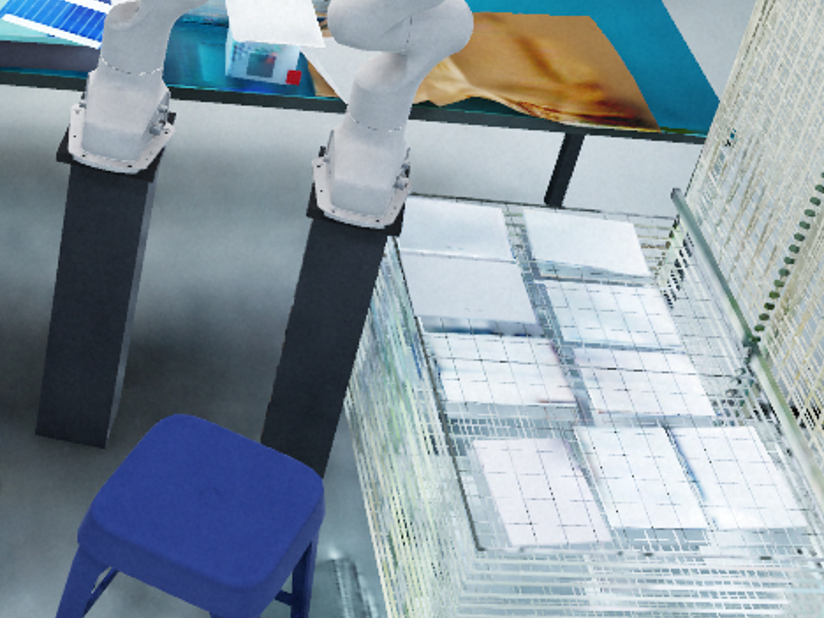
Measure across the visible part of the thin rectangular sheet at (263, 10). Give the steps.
Physical size ≈ 17.0 cm
Endpoints: (227, 7), (315, 15)
Size in pixels = √((315 - 227)² + (15 - 7)²) = 88 px
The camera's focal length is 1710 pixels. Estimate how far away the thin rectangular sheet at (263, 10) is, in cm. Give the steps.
Distance from the camera = focal length × physical size / size in pixels = 1710 × 17.0 / 88 = 330.3 cm
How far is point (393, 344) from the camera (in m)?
3.257
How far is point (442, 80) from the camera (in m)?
3.445
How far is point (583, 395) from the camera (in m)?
3.227
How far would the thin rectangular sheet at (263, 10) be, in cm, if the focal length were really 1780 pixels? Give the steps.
Distance from the camera = focal length × physical size / size in pixels = 1780 × 17.0 / 88 = 343.9 cm
